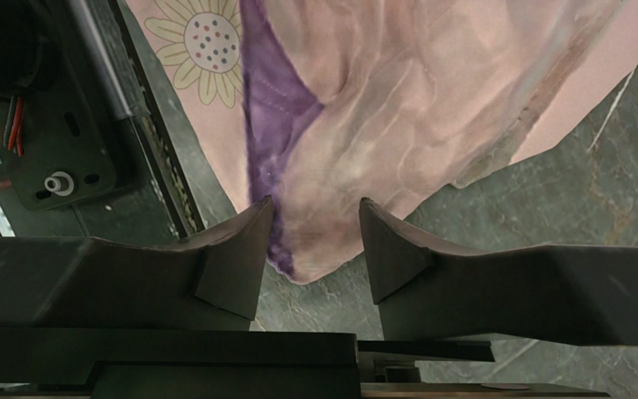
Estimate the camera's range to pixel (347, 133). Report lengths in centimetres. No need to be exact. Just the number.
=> 15
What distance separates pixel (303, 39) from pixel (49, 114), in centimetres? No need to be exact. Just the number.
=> 17
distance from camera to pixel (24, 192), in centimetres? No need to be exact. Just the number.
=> 14
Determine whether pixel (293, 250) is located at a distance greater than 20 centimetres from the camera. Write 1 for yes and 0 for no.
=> 0
